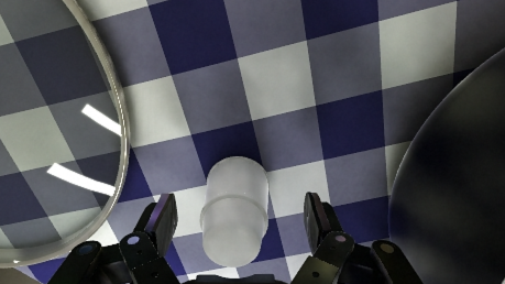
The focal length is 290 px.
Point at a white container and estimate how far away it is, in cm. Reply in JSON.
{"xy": [241, 229], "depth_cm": 14.6}
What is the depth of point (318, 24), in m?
0.172
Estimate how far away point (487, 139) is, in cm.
13.2
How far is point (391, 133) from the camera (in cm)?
19.9
